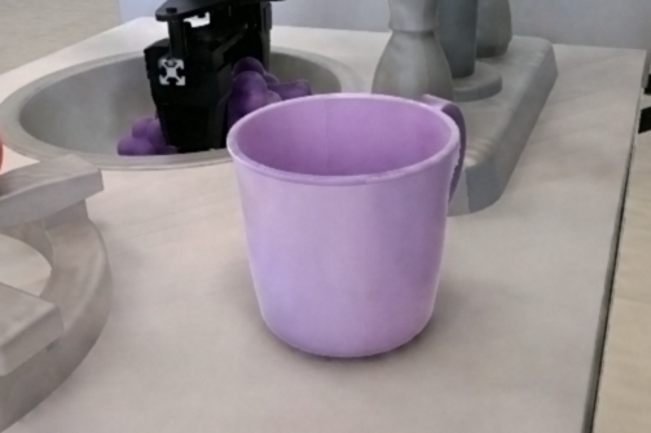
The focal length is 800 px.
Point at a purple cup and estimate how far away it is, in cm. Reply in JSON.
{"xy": [355, 226], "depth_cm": 16.2}
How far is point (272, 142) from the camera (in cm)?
19.7
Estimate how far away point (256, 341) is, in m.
0.19
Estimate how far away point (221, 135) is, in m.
0.34
